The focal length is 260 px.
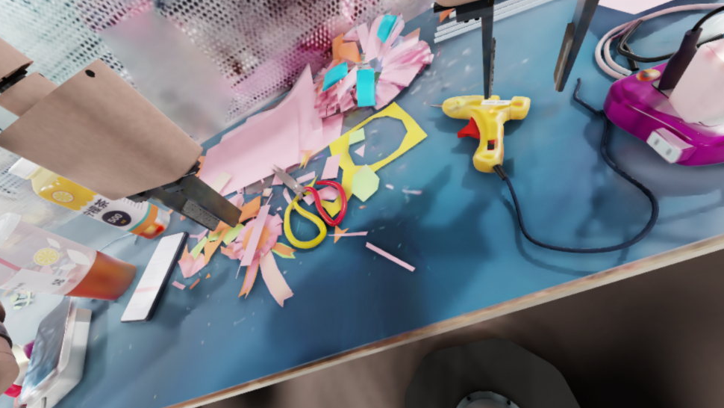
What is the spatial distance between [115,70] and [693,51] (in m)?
0.867

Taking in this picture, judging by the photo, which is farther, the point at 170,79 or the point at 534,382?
the point at 534,382

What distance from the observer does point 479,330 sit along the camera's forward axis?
0.835 m

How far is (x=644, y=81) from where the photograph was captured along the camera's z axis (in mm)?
240

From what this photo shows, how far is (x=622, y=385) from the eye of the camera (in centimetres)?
65.1

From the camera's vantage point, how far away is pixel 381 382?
87.4 centimetres

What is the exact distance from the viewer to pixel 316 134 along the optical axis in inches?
18.89

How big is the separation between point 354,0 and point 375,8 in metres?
0.047

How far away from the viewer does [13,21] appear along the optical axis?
0.453 metres

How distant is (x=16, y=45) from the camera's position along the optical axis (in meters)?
0.478

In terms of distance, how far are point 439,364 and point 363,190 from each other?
2.353 feet

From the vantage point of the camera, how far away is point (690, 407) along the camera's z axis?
0.594m

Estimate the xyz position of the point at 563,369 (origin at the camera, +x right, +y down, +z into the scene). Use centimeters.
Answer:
(55.9, 45.8, 71.0)

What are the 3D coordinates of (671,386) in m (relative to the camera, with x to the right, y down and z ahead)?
(0.749, 0.441, 0.620)

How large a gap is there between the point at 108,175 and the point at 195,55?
0.428 metres

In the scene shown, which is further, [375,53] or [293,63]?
[293,63]

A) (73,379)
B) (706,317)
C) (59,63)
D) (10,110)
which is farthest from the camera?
(706,317)
